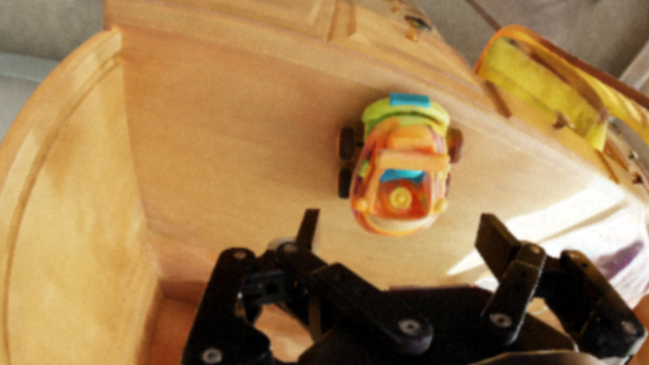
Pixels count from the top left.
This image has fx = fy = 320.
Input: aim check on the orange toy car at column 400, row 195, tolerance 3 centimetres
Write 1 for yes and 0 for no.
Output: 1
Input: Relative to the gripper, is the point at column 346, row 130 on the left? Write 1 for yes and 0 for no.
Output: 1
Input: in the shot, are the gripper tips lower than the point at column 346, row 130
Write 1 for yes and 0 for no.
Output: 1.
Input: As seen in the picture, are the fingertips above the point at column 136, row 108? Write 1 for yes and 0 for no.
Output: 0.
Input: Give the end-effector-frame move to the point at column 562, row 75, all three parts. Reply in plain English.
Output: Move 32.1 centimetres to the right, 10.6 centimetres up and 29.6 centimetres forward.
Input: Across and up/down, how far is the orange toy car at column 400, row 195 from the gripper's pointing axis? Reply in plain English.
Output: The sideways and vertical offset from the gripper's axis to the orange toy car at column 400, row 195 is 1.1 centimetres to the right and 1.0 centimetres down.
